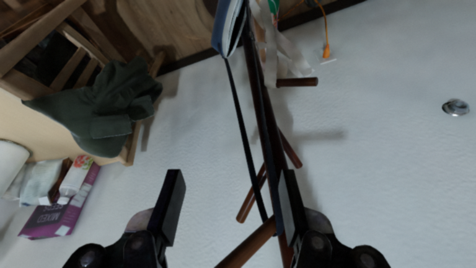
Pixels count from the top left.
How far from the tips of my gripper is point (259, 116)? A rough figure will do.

Point (259, 116) is located 28 cm from the end effector's fingertips.

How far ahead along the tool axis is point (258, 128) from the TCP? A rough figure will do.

The forward distance from the fingertips along the gripper's axis to point (258, 128) is 22 cm.

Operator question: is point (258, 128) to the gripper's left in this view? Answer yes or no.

no

